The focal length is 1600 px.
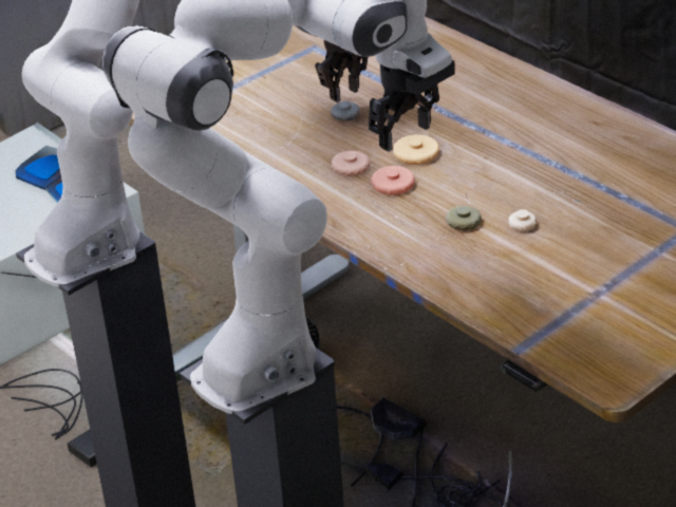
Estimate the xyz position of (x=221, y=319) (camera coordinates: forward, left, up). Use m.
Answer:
(4.241, 0.308, -0.174)

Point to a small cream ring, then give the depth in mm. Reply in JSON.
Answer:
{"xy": [522, 217], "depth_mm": 3010}

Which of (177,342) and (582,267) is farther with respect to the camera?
(177,342)

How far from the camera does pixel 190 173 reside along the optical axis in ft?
7.717

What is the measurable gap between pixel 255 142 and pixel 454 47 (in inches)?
22.02

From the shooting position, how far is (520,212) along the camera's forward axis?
118.93 inches

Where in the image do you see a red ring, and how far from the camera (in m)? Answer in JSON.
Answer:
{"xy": [382, 184], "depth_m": 3.139}

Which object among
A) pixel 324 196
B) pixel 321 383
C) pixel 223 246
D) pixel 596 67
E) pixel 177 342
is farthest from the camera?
pixel 223 246

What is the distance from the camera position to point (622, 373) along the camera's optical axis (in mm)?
2684

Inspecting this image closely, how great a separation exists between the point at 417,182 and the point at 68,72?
74.4 centimetres

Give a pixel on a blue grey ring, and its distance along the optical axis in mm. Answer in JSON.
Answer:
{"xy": [341, 111], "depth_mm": 3362}

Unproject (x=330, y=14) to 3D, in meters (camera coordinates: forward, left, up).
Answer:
(2.535, 0.013, 0.378)

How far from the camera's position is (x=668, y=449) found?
148.07 inches

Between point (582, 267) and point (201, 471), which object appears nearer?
point (582, 267)

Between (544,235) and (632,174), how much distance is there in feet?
0.873

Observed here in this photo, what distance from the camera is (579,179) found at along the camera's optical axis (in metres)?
3.147

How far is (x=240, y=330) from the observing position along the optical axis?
266.1cm

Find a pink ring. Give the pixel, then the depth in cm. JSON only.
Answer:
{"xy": [344, 162], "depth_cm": 320.9}

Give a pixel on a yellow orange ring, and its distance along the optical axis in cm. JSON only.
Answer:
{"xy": [404, 150], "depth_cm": 323.0}

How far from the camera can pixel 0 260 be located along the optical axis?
3987 millimetres

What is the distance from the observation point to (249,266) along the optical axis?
257.3cm

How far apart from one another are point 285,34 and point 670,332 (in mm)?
887

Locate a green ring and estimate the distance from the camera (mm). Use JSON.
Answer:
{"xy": [469, 214], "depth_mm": 3035}
